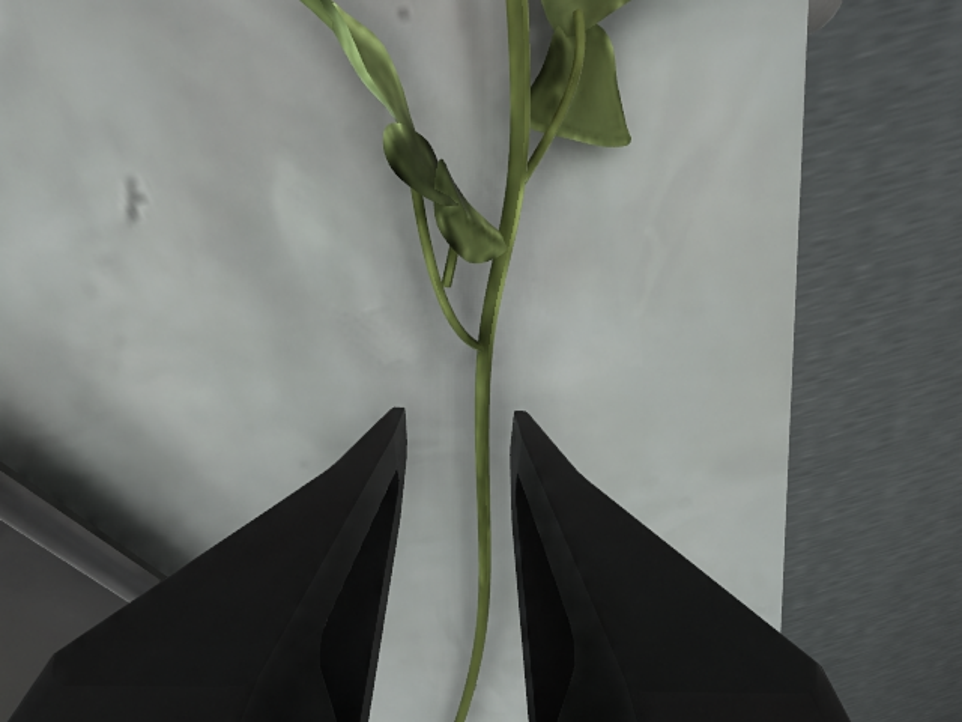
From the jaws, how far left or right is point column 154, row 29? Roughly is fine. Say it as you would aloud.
Left by six centimetres.
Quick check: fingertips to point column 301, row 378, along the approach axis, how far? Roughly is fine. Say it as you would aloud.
Two centimetres.
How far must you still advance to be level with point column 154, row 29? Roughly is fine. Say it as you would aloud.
Three centimetres.
